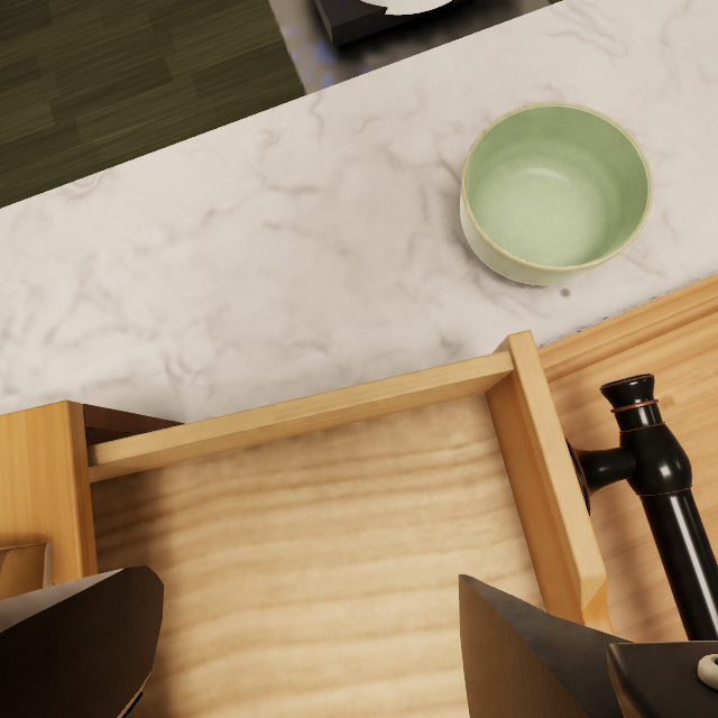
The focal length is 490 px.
Sideways move to line up with the green bowl at [558, 182], please. (Unit: cm) Reply in plain English.
Answer:
It's 15.3 cm right.
Need the vertical delta between the gripper's pointing axis and the green bowl at [558, 182] in end-effector coordinates. (Unit: cm) Reply in plain English.
Answer:
You need 21.3 cm up.
How far forward until the jaws are level with the green bowl at [558, 182]? (Unit: cm) Reply in plain English.
Answer:
The green bowl at [558, 182] is 23.1 cm ahead.
In the picture from the camera on the wrist, what's the up/down difference between the spot at [443, 283] and the gripper's direction line? (Unit: cm) Reply in plain English.
Answer:
I'd say 13.9 cm up.
Relative distance to fingertips: is the spot at [681, 158] or the spot at [596, 545] closer? Reply in plain English.
Answer:
the spot at [596, 545]
How far to go forward till I'm level with the spot at [443, 283]? (Unit: cm) Reply in plain English.
Answer:
Still 23.8 cm.
